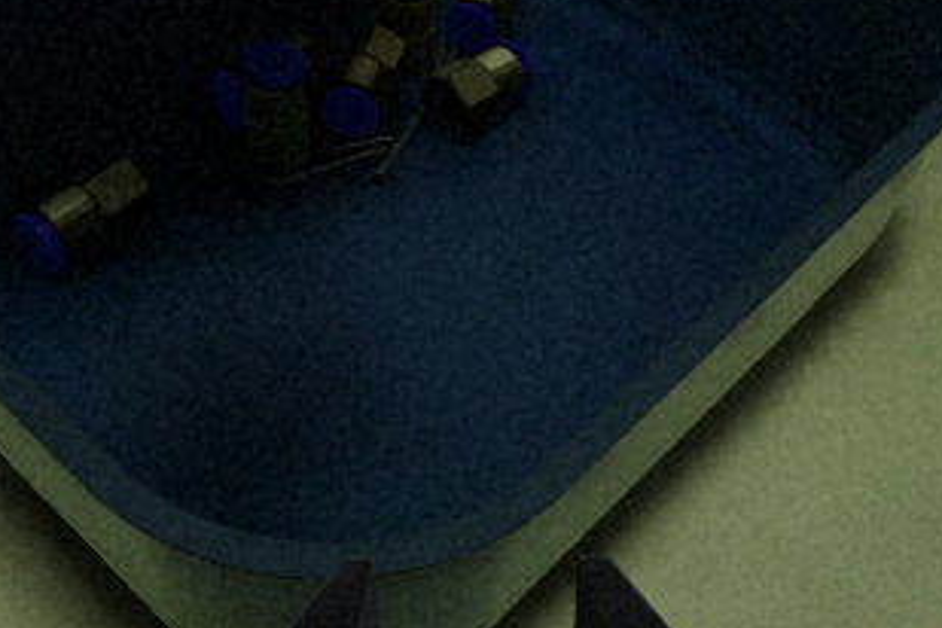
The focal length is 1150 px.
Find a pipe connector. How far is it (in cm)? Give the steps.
Pixel: (382, 62)
Edges: (338, 133), (390, 30)
Apparent size = √((390 − 338)² + (133 − 30)²) = 115 px
Real size ≈ 3.2 cm
Depth = focal length × real size ÷ apparent size = 1150 × 3.2 ÷ 115 = 32.0 cm
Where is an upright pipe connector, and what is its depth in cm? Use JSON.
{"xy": [400, 10], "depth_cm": 30.5}
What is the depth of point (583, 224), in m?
0.30
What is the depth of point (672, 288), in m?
0.29
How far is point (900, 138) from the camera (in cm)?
23.4
